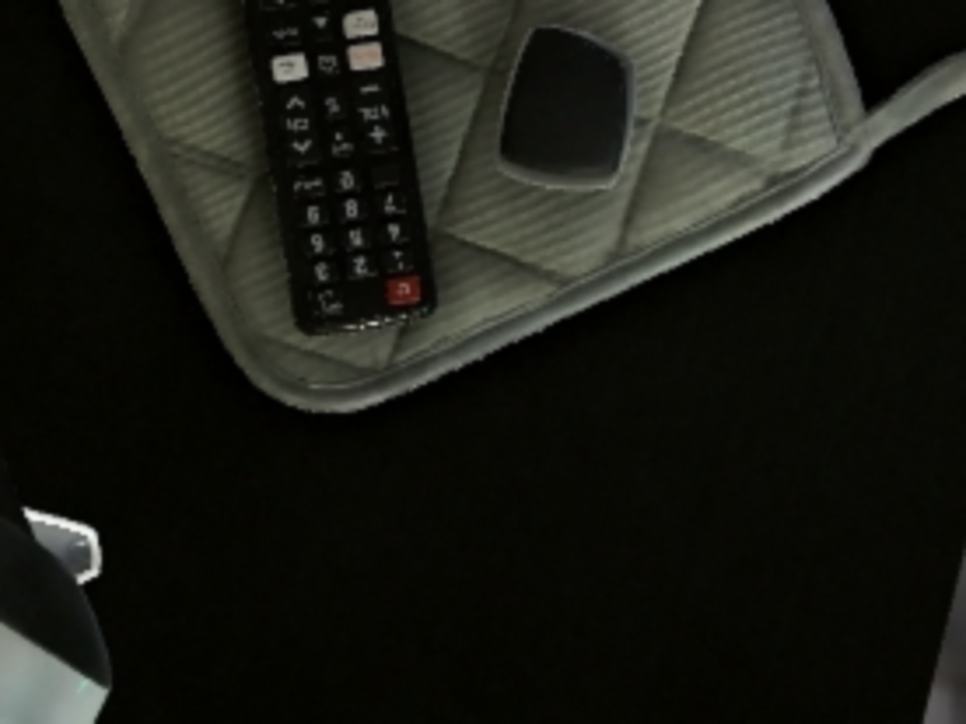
[INFO] sensor-to-black remote control distance: 6.4 ft
